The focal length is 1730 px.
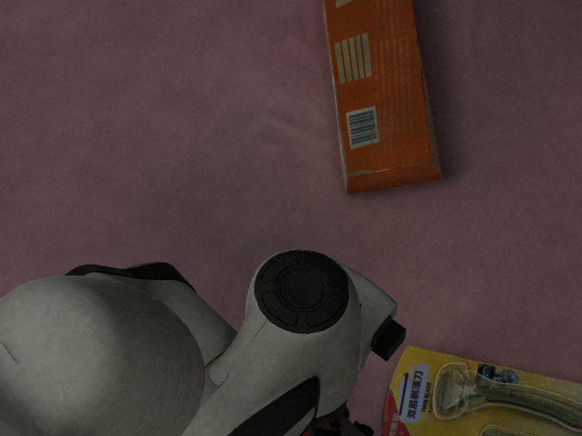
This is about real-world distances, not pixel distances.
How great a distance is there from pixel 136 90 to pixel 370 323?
451 mm

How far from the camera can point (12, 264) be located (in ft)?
5.48

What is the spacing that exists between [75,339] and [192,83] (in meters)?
0.81

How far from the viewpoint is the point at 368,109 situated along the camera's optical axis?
164.2 cm

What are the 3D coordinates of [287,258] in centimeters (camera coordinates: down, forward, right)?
(2.9, 126.0, -0.3)

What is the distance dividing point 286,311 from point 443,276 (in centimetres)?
42.2

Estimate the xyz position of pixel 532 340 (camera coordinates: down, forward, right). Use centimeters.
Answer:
(11.4, 160.4, 22.3)

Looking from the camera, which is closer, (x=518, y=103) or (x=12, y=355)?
(x=12, y=355)

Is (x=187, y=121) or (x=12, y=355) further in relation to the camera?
(x=187, y=121)

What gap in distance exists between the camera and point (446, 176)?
1666mm

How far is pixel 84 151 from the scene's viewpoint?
170.5 centimetres

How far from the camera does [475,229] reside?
1645mm

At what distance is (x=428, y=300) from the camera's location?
162.6 cm

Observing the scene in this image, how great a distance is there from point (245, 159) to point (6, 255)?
0.821 ft

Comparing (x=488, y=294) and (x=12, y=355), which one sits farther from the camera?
(x=488, y=294)

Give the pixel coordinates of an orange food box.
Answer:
[397, 137]

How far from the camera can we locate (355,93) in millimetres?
1649

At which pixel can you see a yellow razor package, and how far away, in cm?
(552, 420), 157.6 cm

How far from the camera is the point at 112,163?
1.70 m
